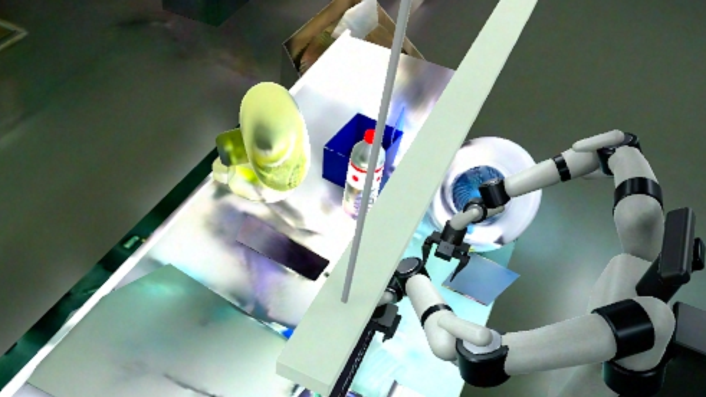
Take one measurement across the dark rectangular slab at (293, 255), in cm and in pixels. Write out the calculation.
Real span ≈ 19.7 cm
Edge pixels: (241, 227), (322, 271)
Span in the image = √((322 - 241)² + (271 - 227)²) = 92 px
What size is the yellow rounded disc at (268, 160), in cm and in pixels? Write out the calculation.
Real span ≈ 23.7 cm
Edge pixels: (246, 93), (282, 199)
Span in the image = √((282 - 246)² + (199 - 93)²) = 112 px
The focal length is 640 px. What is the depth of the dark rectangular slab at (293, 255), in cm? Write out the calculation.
Depth = focal length · real span / span in the image = 640 · 19.7 / 92 = 137.0 cm
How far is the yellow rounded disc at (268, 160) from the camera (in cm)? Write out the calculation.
Depth = focal length · real span / span in the image = 640 · 23.7 / 112 = 135.4 cm
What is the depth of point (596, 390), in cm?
126.8
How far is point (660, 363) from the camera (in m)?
1.049
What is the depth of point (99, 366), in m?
1.067
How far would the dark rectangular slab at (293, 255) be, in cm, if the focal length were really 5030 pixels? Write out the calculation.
Depth = focal length · real span / span in the image = 5030 · 19.7 / 92 = 1077.1 cm
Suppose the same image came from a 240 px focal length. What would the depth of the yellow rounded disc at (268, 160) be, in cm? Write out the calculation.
Depth = focal length · real span / span in the image = 240 · 23.7 / 112 = 50.8 cm
